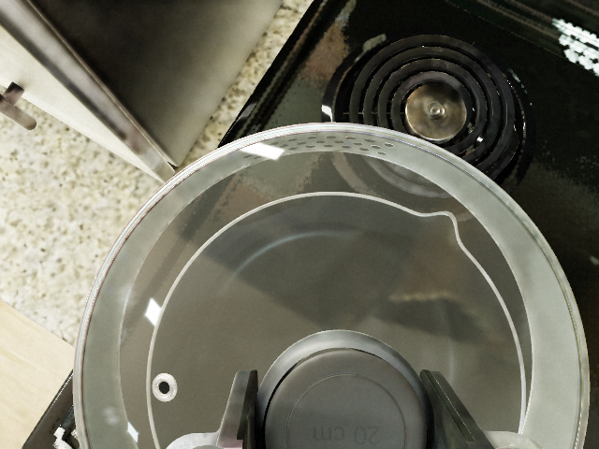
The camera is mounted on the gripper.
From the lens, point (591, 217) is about 34.2 cm away.
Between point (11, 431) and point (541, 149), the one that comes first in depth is point (541, 149).
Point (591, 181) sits 34.8 cm from the camera.
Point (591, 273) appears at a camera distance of 33.2 cm.
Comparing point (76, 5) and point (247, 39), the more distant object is point (247, 39).
